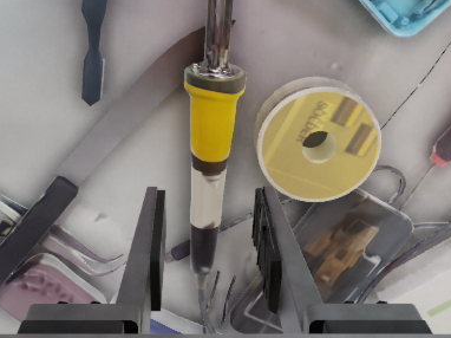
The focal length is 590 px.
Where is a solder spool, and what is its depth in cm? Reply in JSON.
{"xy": [293, 114], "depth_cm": 29.9}
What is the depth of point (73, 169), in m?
0.326
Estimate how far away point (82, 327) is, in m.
0.132
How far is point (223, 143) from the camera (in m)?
0.303
